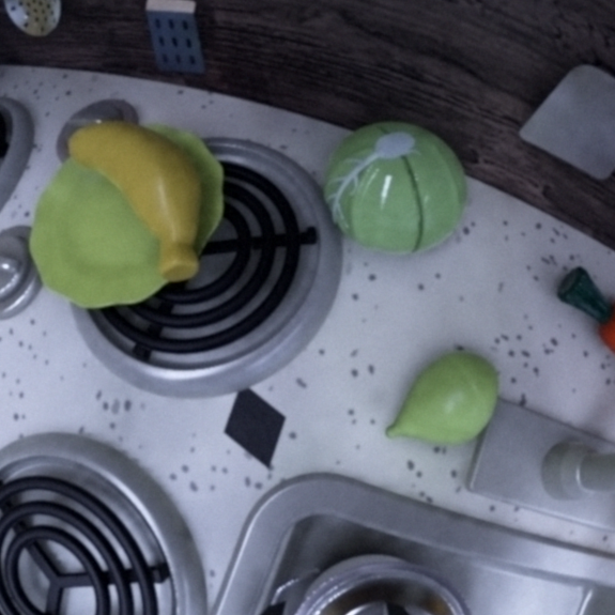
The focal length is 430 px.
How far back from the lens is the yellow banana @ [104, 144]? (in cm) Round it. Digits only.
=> 17
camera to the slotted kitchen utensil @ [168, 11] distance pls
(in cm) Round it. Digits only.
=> 16
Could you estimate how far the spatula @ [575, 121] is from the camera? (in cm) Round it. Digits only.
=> 14
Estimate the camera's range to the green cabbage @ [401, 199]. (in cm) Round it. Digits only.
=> 17
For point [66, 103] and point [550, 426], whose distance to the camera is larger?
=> point [66, 103]
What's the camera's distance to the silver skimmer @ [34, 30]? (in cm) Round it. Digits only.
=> 18
